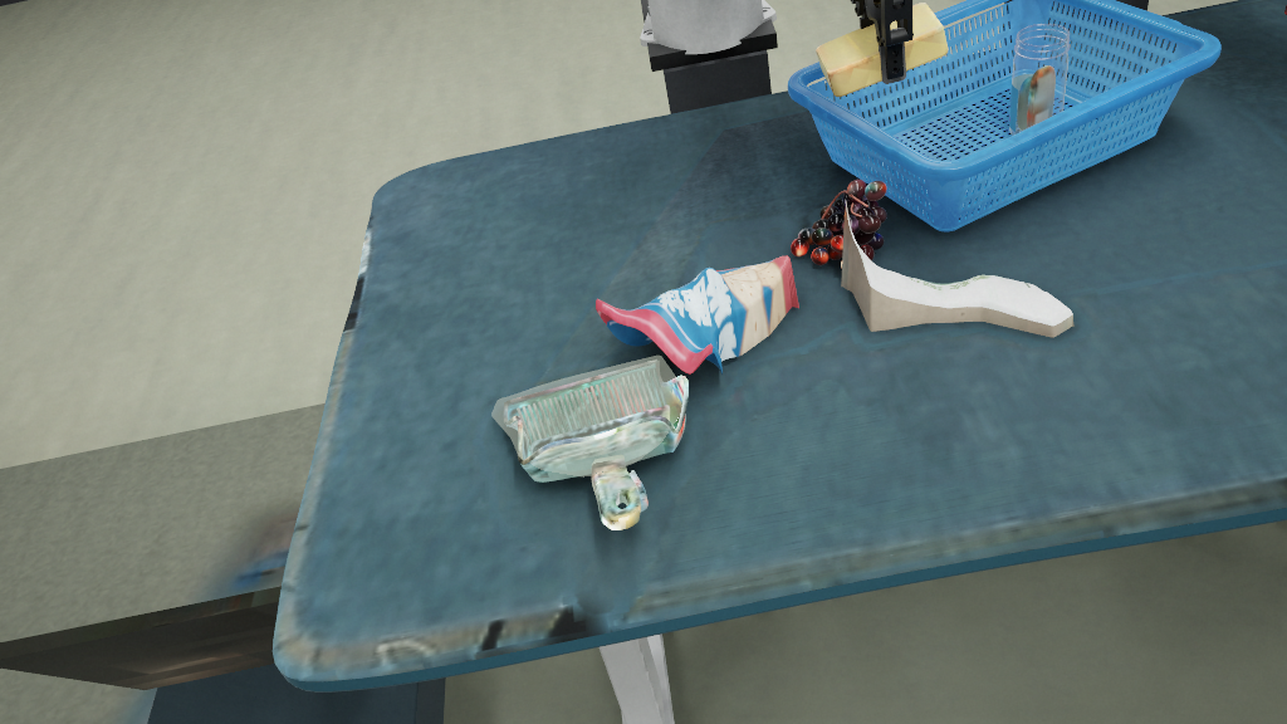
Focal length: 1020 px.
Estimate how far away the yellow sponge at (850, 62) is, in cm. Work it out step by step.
True size: about 5.2 cm
Edges: (823, 73), (878, 51)
Size in the image = sqrt((878 - 823)^2 + (73 - 51)^2) = 59 px
Depth = focal length * true size / size in the image = 1020 * 5.2 / 59 = 89.9 cm
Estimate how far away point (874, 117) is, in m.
1.123
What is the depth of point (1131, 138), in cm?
101.9
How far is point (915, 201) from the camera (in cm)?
99.1
